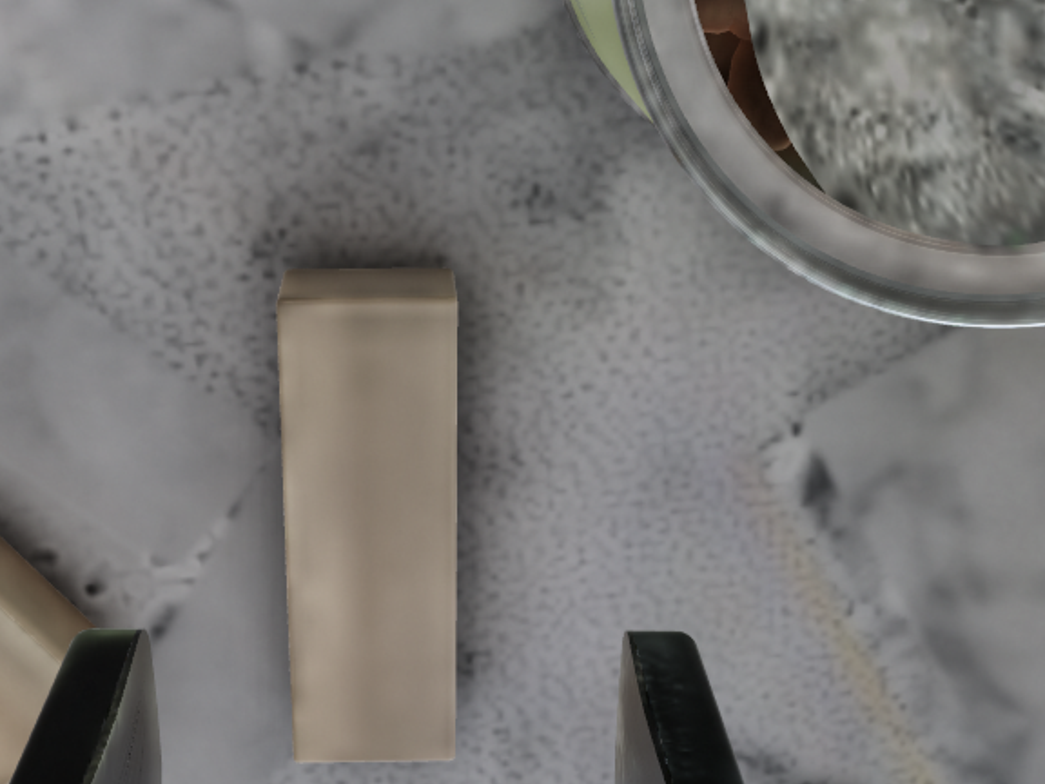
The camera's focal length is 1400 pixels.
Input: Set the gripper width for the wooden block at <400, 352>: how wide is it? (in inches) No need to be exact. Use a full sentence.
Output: To grasp the wooden block at <400, 352>, the gripper must open about 1 in.
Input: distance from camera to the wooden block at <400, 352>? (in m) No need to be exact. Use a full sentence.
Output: The wooden block at <400, 352> is at a depth of 0.19 m.
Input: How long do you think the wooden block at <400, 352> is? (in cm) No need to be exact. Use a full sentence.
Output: Taking its longest dimension, the wooden block at <400, 352> measures about 8 cm.
